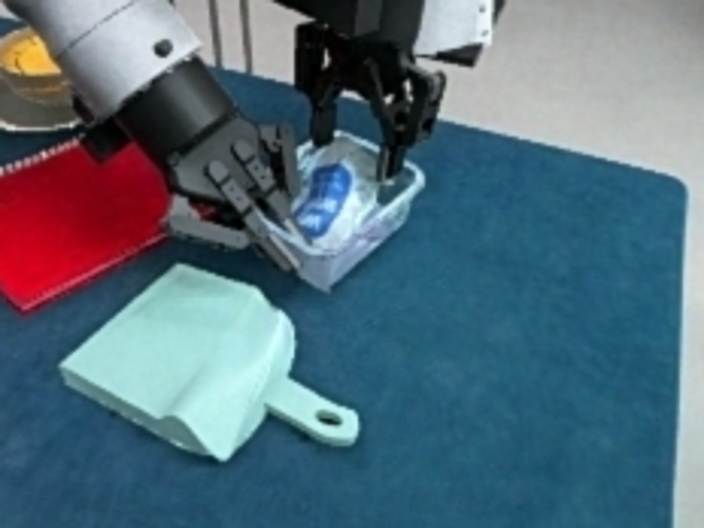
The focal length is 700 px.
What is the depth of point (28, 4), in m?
0.450
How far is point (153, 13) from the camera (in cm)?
47.0
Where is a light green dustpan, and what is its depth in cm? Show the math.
Pixel: (213, 338)
Opposite edges: (182, 446), (265, 297)
Apparent size = √((265 - 182)² + (446 - 297)²) = 171 px
True size ≈ 12.0 cm
Distance = focal length · true size / apparent size = 700 · 12.0 / 171 = 49.1 cm
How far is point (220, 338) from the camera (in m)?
0.495
